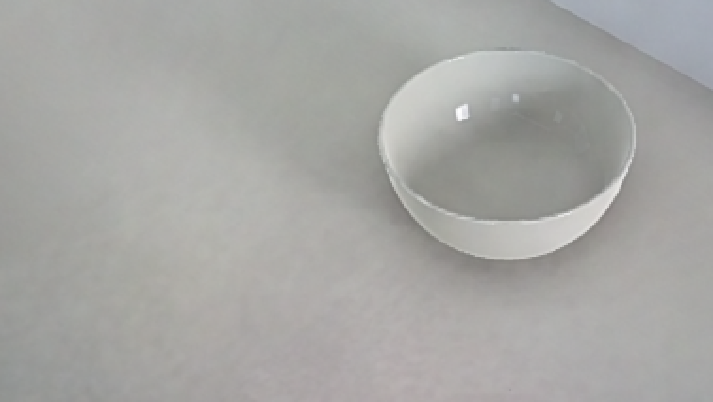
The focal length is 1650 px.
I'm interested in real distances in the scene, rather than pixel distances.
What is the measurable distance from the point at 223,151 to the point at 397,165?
110mm

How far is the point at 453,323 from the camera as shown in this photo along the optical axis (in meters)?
0.77

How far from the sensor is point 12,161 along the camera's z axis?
0.87 meters

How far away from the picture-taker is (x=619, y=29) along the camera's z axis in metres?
0.90

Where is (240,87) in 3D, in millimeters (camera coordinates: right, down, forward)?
(-63, -61, 898)

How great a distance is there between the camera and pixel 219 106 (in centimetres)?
88.8

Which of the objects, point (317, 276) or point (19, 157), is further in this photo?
point (19, 157)

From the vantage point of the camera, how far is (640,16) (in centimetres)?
88.7

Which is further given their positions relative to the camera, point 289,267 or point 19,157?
point 19,157

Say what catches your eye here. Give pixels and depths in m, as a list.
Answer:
- white bowl (530, 136): 0.833 m

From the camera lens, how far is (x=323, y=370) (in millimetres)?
757

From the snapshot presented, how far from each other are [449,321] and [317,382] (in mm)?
69

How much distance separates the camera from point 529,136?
834 mm

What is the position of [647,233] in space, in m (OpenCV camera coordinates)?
(0.142, 0.016, 0.805)

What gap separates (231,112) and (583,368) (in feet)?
0.82

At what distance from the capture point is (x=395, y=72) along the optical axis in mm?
899

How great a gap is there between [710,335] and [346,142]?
219mm
